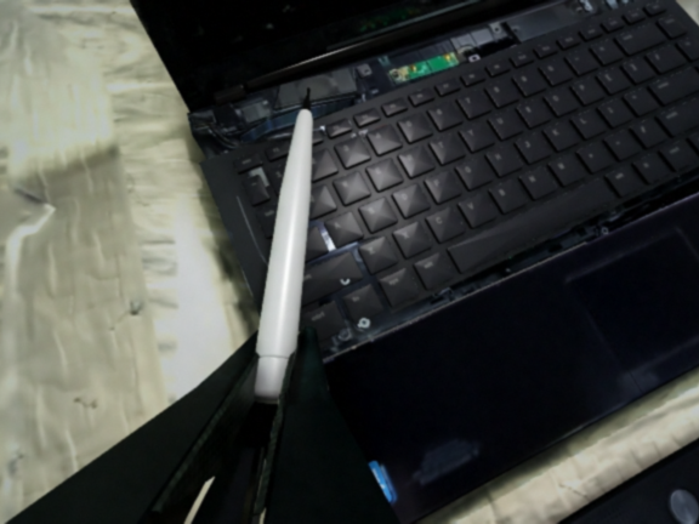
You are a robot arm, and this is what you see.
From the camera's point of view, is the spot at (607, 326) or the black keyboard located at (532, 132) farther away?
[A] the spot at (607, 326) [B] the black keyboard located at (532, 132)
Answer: [B] the black keyboard located at (532, 132)
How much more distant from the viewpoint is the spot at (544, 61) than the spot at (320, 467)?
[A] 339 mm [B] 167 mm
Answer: [B] 167 mm
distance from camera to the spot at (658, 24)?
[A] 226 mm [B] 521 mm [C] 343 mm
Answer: [A] 226 mm
